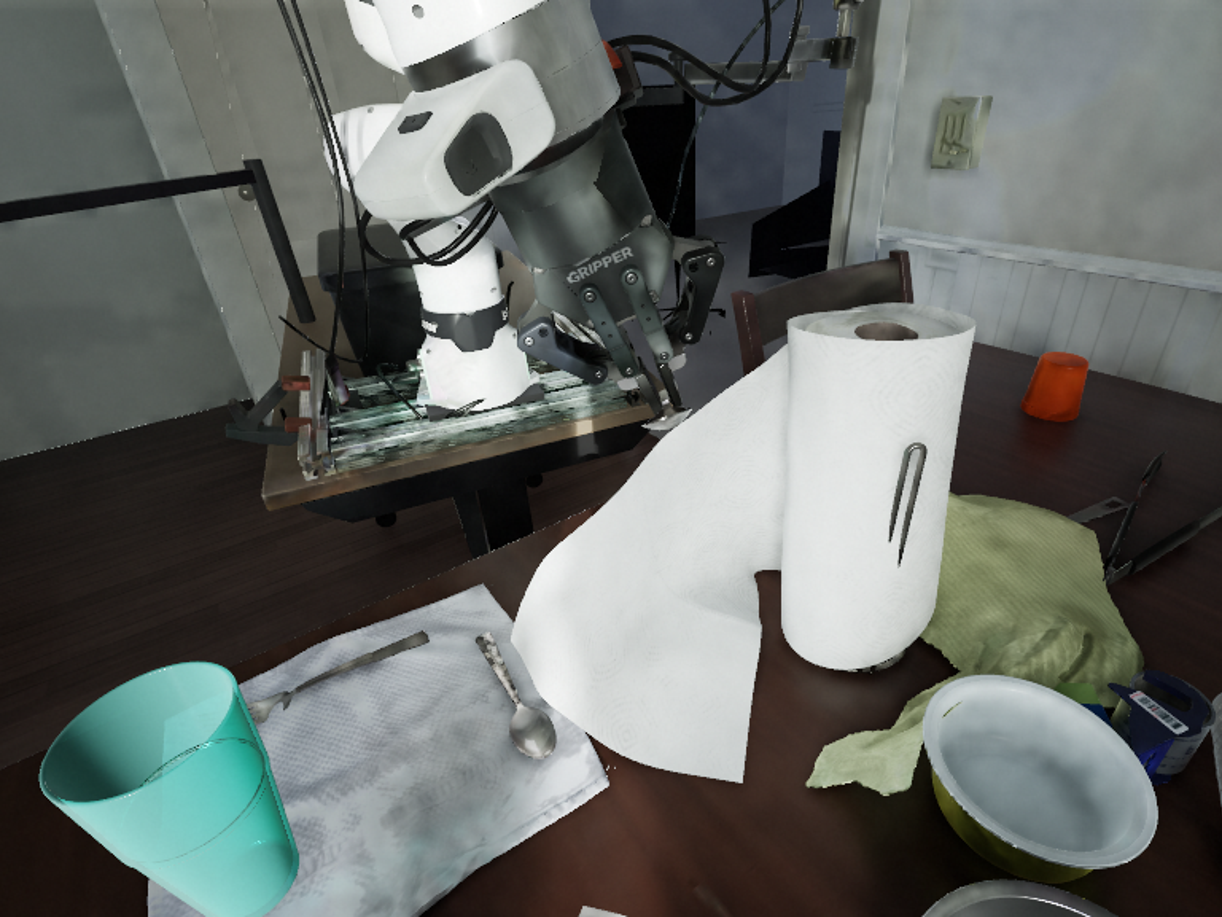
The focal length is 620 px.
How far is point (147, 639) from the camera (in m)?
1.655
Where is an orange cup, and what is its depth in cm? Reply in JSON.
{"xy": [1060, 378], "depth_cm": 89.9}
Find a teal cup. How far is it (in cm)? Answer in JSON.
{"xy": [171, 772], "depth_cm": 30.6}
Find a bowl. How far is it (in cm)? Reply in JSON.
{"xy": [1054, 790], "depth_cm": 44.5}
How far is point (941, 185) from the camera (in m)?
1.192
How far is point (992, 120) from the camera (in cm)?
108.5
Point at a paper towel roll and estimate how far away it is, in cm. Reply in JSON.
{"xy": [689, 624], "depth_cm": 56.5}
